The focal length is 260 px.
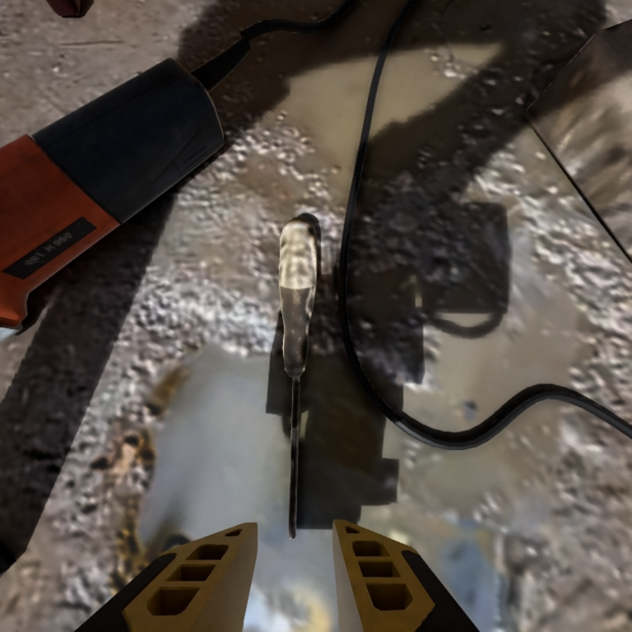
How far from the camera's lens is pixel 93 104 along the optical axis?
0.521 ft

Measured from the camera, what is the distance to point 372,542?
0.308ft

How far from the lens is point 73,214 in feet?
0.521

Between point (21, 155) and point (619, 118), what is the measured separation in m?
0.367

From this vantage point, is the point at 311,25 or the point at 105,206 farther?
the point at 311,25

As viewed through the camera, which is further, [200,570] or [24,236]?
[24,236]

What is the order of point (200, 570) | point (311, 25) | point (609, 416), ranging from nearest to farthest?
point (200, 570)
point (609, 416)
point (311, 25)

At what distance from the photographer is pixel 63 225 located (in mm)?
159

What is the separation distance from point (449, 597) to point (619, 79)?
290 millimetres

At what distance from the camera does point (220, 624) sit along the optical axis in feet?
0.242

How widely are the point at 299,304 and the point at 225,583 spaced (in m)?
0.128

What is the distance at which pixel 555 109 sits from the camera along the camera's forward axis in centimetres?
20.0

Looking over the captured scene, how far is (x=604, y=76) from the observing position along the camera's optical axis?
6.75 inches

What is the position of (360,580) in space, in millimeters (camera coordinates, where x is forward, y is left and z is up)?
(73, -12, -73)

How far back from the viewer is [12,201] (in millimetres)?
142

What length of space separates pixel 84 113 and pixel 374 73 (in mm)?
218

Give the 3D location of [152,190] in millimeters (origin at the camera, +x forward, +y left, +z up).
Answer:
(186, 116, 89)
